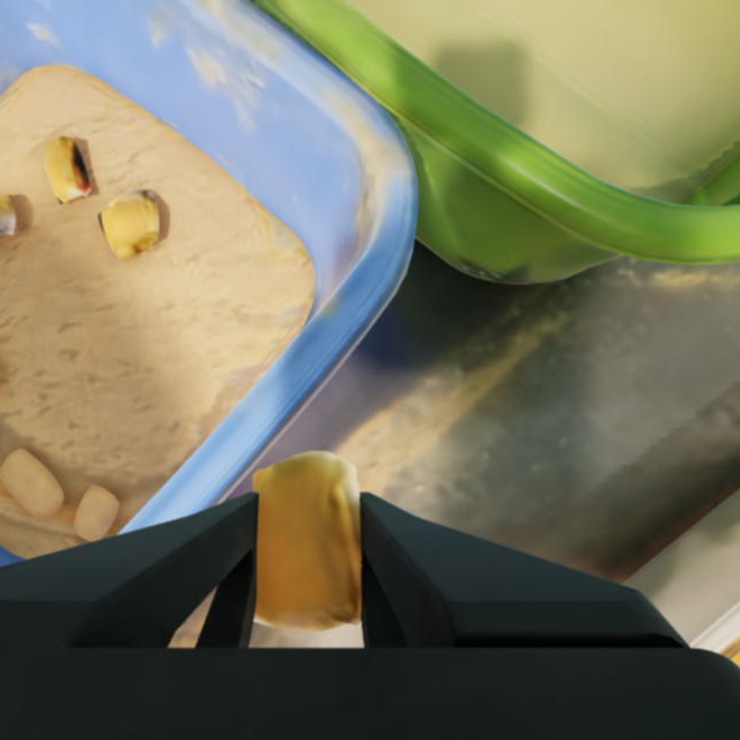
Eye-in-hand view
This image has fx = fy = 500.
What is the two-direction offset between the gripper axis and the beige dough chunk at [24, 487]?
Go 13.9cm to the left and 4.9cm down.
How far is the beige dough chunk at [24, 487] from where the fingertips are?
That's about 18.3cm.
